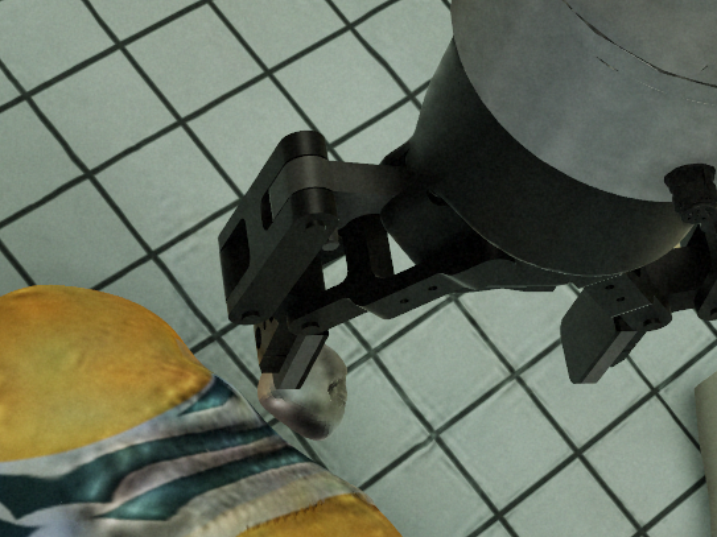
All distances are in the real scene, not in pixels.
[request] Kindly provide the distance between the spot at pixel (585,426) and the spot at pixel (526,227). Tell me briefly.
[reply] Straight line: 32.5 cm.
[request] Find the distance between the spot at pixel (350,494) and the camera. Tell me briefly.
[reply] About 66.2 cm.
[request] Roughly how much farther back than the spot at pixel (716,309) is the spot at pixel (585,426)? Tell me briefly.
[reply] Estimated 21.5 cm.
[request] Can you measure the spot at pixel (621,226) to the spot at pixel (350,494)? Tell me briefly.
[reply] Straight line: 18.1 cm.
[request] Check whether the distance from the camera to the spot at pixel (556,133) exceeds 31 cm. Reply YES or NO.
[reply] YES
